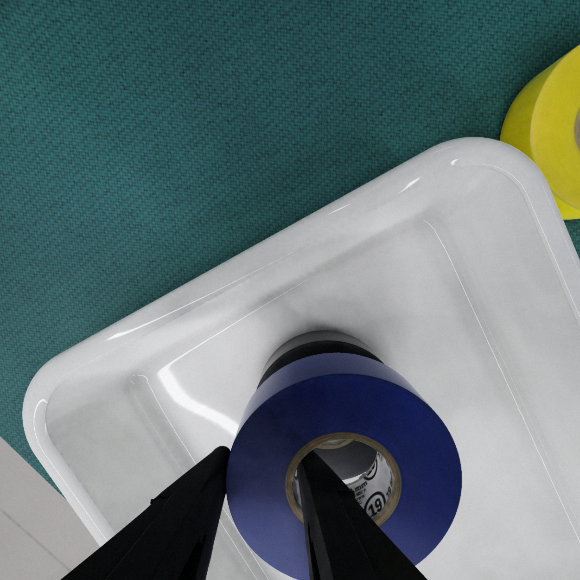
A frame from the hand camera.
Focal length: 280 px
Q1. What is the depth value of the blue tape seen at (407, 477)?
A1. 90 mm

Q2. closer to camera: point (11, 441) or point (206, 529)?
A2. point (206, 529)

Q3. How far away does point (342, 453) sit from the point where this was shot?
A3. 137 mm

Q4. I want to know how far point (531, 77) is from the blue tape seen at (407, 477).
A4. 184 mm

